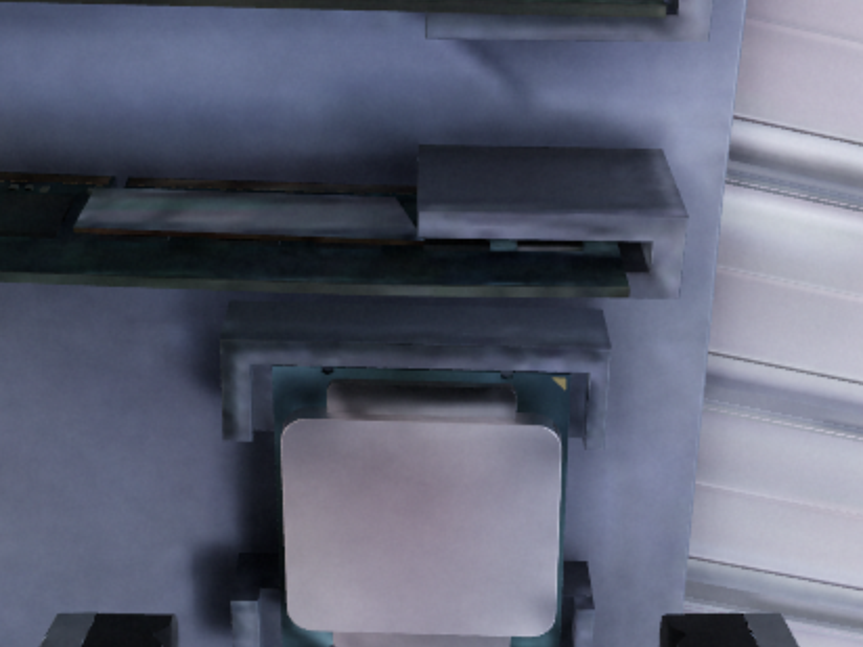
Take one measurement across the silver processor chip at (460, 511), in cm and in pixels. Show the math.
Actual size ≈ 4.4 cm
Edge pixels: (276, 507), (565, 514)
Apparent size = √((565 - 276)² + (514 - 507)²) = 289 px
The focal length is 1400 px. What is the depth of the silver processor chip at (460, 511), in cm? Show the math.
Distance = focal length · actual size / apparent size = 1400 · 4.4 / 289 = 21.3 cm
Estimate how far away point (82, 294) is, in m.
0.215
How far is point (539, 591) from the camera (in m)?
0.221
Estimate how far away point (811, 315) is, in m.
0.223
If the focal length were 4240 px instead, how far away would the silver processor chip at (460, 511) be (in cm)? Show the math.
Distance = focal length · actual size / apparent size = 4240 · 4.4 / 289 = 64.6 cm
